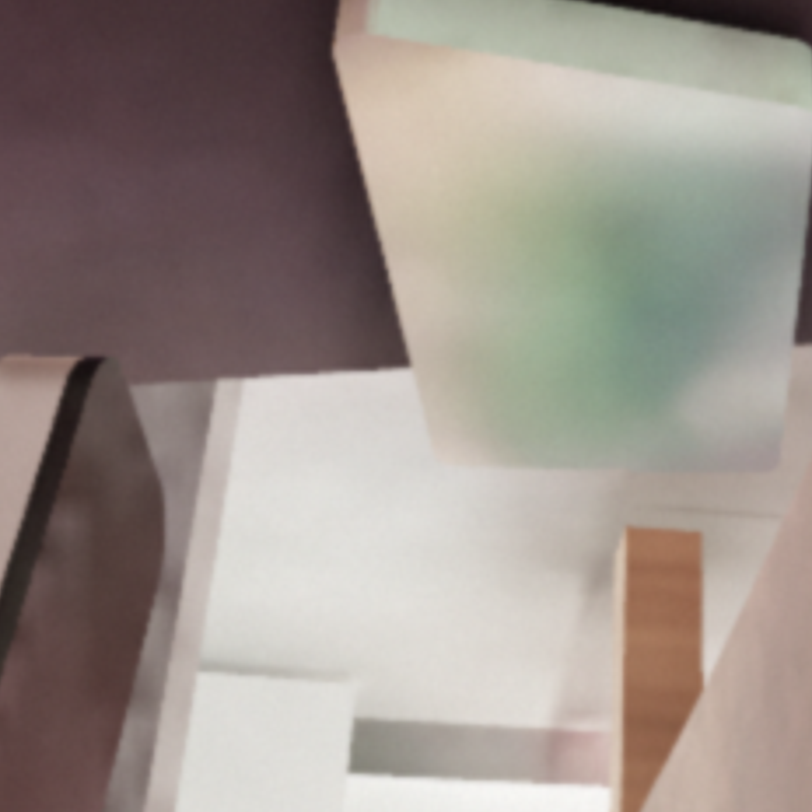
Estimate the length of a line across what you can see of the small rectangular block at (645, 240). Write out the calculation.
Physical size ≈ 3.0 cm
Edge pixels: (374, 210), (804, 258)
Size in the image = √((804 − 374)² + (258 − 210)²) = 433 px
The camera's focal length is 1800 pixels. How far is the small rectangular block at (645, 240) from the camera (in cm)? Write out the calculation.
Depth = focal length × physical size / size in the image = 1800 × 3.0 / 433 = 12.5 cm
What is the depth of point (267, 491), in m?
1.24
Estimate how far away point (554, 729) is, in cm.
163.7
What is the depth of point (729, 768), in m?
0.75
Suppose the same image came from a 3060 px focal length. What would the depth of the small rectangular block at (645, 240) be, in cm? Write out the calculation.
Depth = focal length × physical size / size in the image = 3060 × 3.0 / 433 = 21.2 cm
